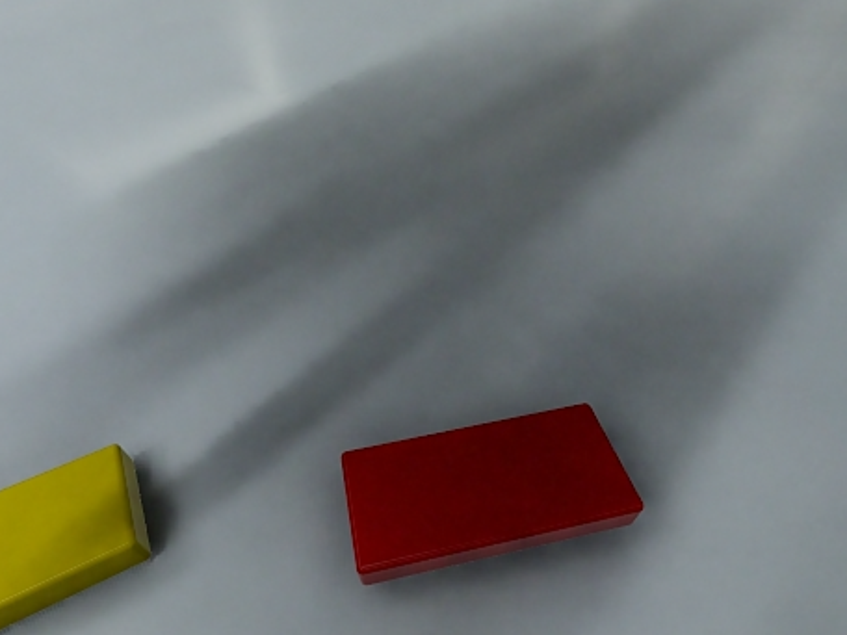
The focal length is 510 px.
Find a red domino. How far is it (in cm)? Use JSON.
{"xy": [567, 448], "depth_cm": 8.1}
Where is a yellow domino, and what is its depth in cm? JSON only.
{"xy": [71, 546], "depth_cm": 7.4}
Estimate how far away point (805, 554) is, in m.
0.076
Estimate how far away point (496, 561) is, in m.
0.077
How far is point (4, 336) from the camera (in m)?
0.113
